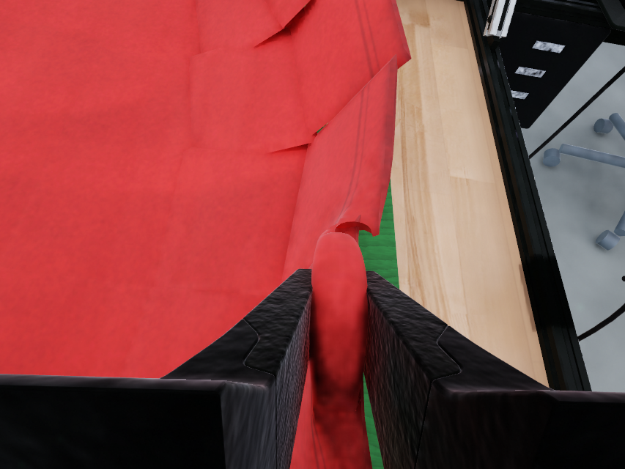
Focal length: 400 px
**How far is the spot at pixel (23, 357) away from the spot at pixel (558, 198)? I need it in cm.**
159.4 centimeters

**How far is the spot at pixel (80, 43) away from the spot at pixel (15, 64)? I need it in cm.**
3.9 centimeters

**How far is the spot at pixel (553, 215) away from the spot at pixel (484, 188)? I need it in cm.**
118.0 centimeters

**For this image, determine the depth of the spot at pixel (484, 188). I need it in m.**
0.382 meters

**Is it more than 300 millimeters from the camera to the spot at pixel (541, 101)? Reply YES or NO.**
YES

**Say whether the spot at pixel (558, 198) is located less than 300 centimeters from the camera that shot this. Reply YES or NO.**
YES

